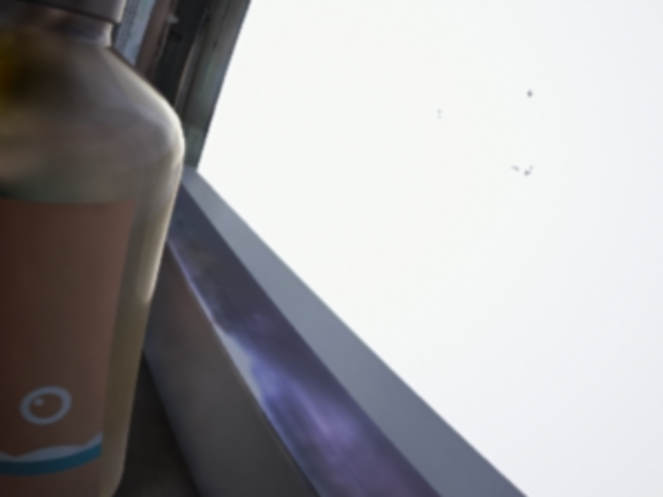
depth of the spot at pixel (x=169, y=164) 6.7 cm
Report the point-to-point distance between the soap bottle at (x=44, y=348) and the spot at pixel (x=256, y=468). 5.9 cm
Estimate the true distance between the spot at pixel (x=63, y=471) and the spot at pixel (x=166, y=54). 47.9 cm
Camera-to-soap bottle at (x=44, y=348) range? 5.6 cm
Now find how far the spot at pixel (x=126, y=94) is from the spot at pixel (x=155, y=459). 11.8 cm
Is the spot at pixel (x=256, y=468) farther from the camera than the spot at pixel (x=166, y=54), or is it the other way around? the spot at pixel (x=166, y=54)
Out of the spot at pixel (x=63, y=471) and the spot at pixel (x=164, y=18), which one is the farther away? the spot at pixel (x=164, y=18)
distance the spot at pixel (x=169, y=164) and the spot at pixel (x=164, y=18) 45.8 cm
